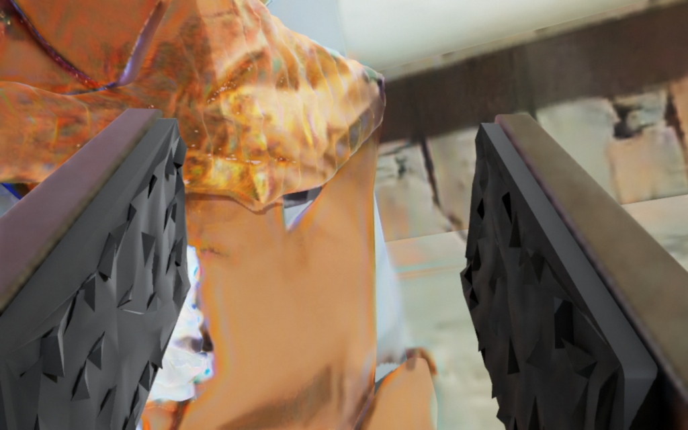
how far do my fingers have to go to hit point (298, 402), each way
In inches, please. No need to be exact. Answer: Go 1 in left, 11 in down and 13 in forward.
How far is point (118, 64) from where the fingertips are? In inches, please. No need to be exact. Answer: Around 14 in, I'd say.
Compute the depth of point (66, 62) in camera coordinates. In inches, please. No need to be exact. Answer: Somewhere near 15 in.
Could you work out how far sideways the hand must move to line up with point (66, 62)? In inches, please. No need to be exact. Answer: Best guess: 5 in left.
